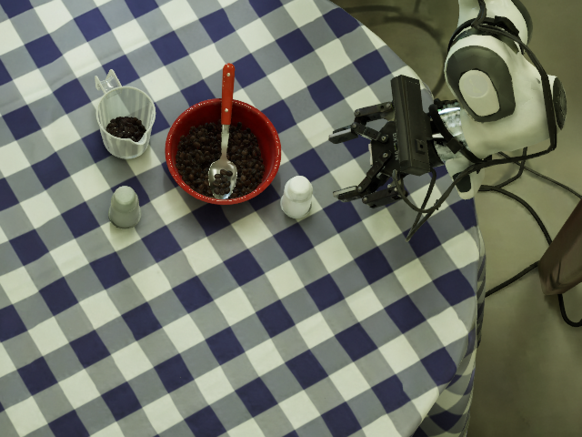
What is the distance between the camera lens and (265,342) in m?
3.024

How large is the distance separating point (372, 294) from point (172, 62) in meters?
0.454

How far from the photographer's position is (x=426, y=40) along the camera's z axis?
4059 millimetres

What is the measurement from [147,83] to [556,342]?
3.442 feet

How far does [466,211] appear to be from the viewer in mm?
3119

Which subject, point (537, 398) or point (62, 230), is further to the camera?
point (537, 398)

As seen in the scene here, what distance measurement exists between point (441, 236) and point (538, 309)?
813 mm

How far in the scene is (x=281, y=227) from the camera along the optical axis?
3.091m

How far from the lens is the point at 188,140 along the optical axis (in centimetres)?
310.1

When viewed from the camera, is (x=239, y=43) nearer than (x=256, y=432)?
No

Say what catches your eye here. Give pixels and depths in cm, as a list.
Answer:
- red bowl (209, 115): 311.4 cm
- red-handled spoon (227, 76): 308.7 cm
- clear cup (125, 104): 310.4 cm

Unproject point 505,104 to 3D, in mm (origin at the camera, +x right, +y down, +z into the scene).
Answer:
(279, -149, 2845)

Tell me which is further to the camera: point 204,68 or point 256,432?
point 204,68

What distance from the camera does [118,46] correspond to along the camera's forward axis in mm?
3180

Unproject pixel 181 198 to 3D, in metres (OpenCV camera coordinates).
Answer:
(-0.155, -0.028, 3.096)

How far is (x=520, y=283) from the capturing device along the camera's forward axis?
3.888 metres

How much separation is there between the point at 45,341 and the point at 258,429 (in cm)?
31.7

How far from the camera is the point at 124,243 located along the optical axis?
3065mm
